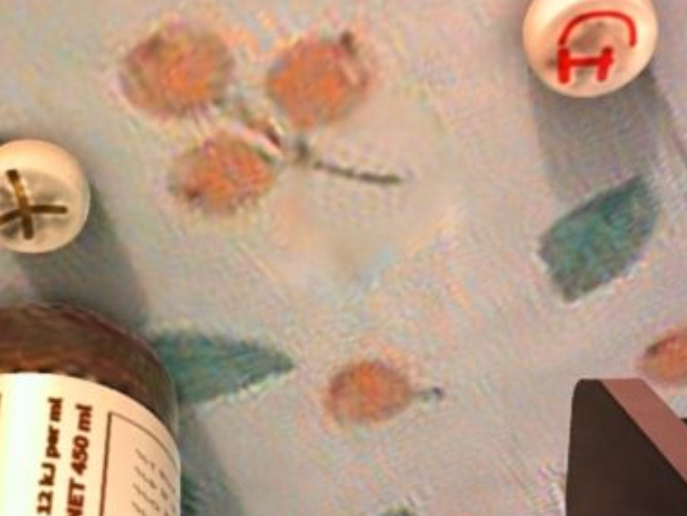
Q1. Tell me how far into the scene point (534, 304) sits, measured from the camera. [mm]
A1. 290 millimetres.

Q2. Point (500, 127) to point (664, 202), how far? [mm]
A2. 44 millimetres.

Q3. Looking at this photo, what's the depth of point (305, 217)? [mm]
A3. 265 millimetres.

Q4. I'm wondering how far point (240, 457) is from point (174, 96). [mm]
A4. 114 millimetres.

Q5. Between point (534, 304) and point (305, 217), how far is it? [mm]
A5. 62 millimetres.

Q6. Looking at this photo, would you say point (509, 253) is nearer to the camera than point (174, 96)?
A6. No.

